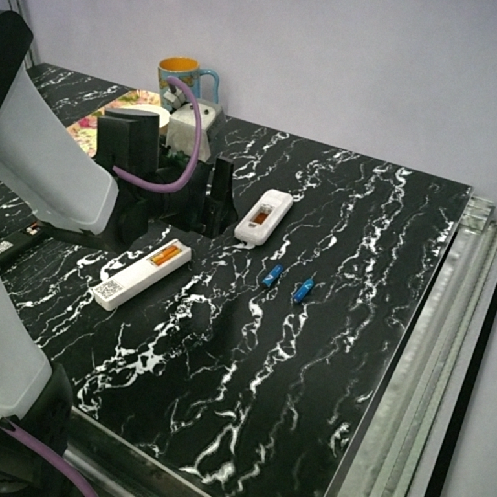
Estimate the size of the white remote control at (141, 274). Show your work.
Physical span ≈ 15.3 cm
Edges: (97, 302), (188, 247)
Span in the image = √((188 - 97)² + (302 - 247)²) = 106 px
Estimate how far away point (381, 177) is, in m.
0.933
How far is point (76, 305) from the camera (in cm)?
68.3
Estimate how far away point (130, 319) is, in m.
0.665
